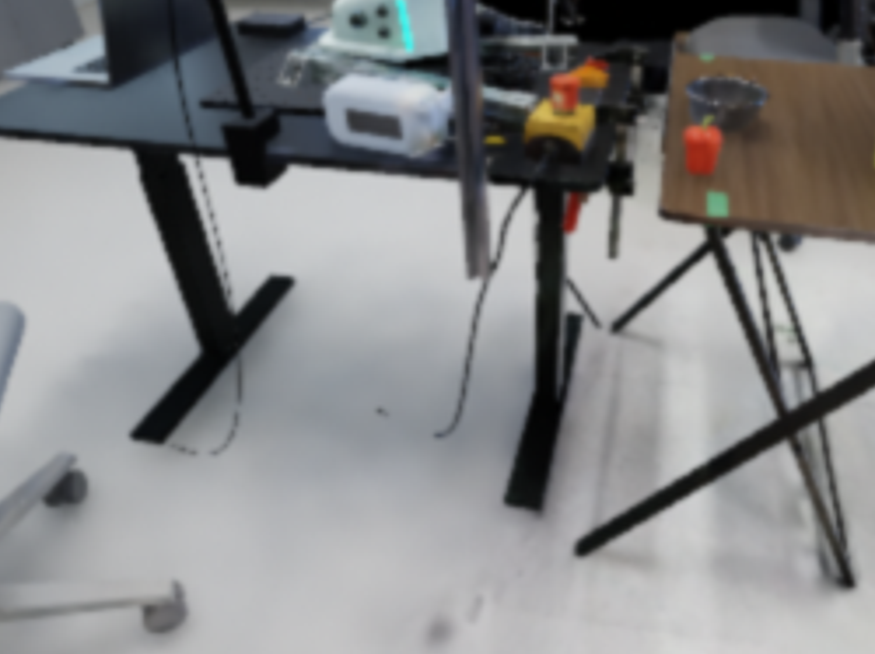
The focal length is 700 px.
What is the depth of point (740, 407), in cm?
156.4
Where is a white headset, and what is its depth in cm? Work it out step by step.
Location: (393, 120)
Opposite edges: (326, 107), (447, 124)
Size in the image = sqrt((447 - 326)**2 + (124 - 107)**2) = 122 px
True size ~ 16.7 cm
Distance from the camera = focal length * true size / size in the image = 700 * 16.7 / 122 = 95.8 cm
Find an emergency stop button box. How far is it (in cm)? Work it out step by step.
Location: (575, 138)
Opposite edges: (560, 77), (560, 163)
Size in the image = 163 - 77 = 86 px
True size ~ 10.8 cm
Distance from the camera = focal length * true size / size in the image = 700 * 10.8 / 86 = 87.9 cm
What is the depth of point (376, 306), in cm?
185.3
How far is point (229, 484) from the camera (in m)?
1.378
